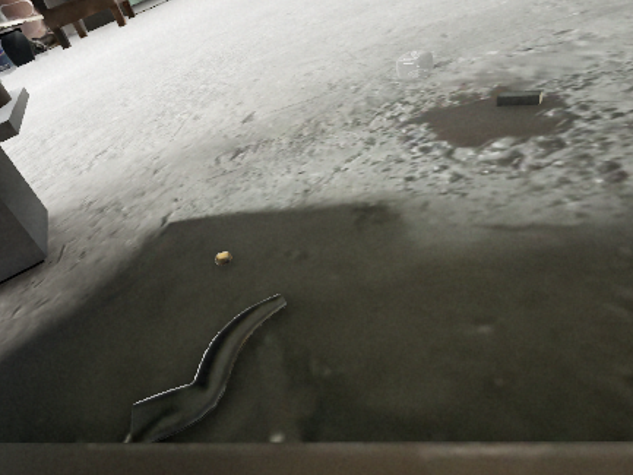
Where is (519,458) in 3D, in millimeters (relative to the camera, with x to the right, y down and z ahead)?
(63, 71, 144)

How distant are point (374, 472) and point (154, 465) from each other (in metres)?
0.090

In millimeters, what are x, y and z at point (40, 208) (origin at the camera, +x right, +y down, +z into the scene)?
(-319, -33, 444)

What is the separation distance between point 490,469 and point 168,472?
0.387ft

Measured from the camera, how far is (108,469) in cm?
16.8

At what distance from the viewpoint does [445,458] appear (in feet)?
0.484

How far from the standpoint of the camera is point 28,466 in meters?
0.176

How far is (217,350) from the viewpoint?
225 mm

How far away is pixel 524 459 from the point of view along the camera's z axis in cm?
14.3

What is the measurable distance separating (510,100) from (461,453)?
0.325 meters

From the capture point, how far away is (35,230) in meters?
0.385

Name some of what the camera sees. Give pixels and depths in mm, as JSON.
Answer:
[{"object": "dark rectangular block", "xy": [502, 101], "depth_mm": 391}, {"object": "bent dark strip", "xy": [221, 352], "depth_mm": 223}]

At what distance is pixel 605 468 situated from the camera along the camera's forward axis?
13.7 centimetres

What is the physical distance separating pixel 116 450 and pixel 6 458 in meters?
0.063

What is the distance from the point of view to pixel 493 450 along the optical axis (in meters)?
0.147
